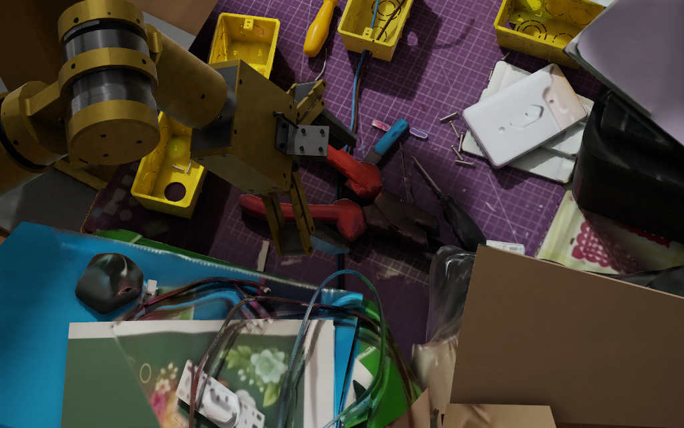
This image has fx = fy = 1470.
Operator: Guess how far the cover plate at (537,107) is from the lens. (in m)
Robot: around 1.6 meters
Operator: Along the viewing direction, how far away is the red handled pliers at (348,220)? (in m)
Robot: around 1.5 meters
